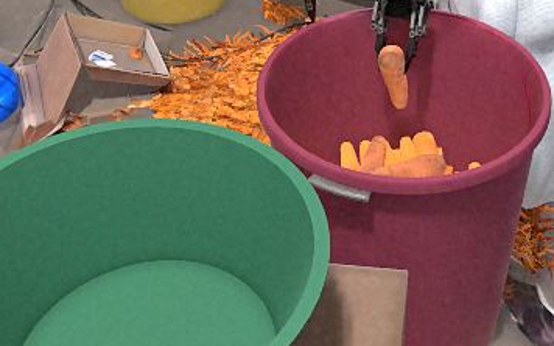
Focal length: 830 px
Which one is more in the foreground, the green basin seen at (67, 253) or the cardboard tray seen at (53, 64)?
The green basin is nearer.
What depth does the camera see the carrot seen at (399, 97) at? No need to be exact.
Estimated at 1.4 meters.
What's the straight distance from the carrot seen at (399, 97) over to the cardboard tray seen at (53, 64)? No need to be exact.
My estimate is 1.1 meters.
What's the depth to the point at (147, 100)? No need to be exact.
It's roughly 2.1 meters from the lens.
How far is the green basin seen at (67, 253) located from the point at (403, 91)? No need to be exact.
Approximately 0.6 meters.
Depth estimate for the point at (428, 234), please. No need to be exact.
Around 1.2 meters.
